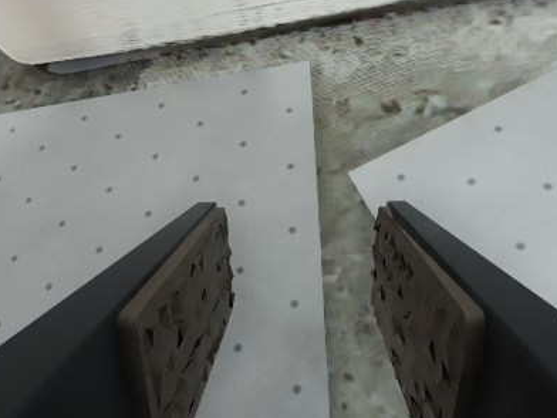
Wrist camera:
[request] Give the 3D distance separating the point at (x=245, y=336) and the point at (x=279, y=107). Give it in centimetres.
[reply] About 7.7 cm.
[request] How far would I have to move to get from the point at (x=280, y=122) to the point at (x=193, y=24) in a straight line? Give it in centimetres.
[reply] About 4.9 cm.
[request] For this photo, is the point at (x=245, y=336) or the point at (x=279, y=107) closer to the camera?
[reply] The point at (x=245, y=336).
